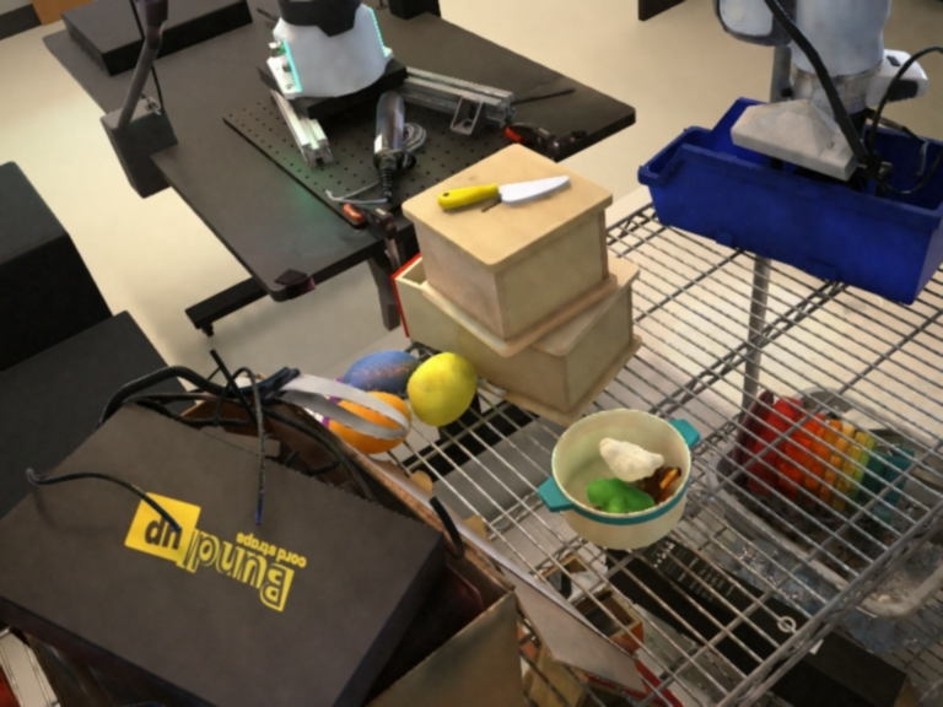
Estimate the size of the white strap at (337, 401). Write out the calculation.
True span: about 10.0 cm
Endpoints: (288, 382), (408, 430)
Span in the image = sqrt((408 - 288)^2 + (430 - 382)^2) = 129 px
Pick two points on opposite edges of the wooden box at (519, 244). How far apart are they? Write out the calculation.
True span: about 22.2 cm
Endpoints: (424, 296), (612, 195)
Span in the image = sqrt((612 - 424)^2 + (296 - 195)^2) = 213 px
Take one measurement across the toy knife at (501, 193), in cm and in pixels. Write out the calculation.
True span: about 12.1 cm
Endpoints: (437, 200), (564, 187)
Span in the image = sqrt((564 - 437)^2 + (200 - 187)^2) = 128 px
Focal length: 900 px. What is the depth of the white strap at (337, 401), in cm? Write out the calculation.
Distance = focal length * true span / span in the image = 900 * 10.0 / 129 = 69.8 cm
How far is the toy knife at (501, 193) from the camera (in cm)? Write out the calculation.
Distance = focal length * true span / span in the image = 900 * 12.1 / 128 = 85.1 cm
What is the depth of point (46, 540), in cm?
55.4
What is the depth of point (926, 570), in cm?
126.8
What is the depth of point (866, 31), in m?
0.865
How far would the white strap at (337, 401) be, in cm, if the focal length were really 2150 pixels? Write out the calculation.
Distance = focal length * true span / span in the image = 2150 * 10.0 / 129 = 166.7 cm
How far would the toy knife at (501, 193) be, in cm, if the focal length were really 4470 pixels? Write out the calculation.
Distance = focal length * true span / span in the image = 4470 * 12.1 / 128 = 422.6 cm
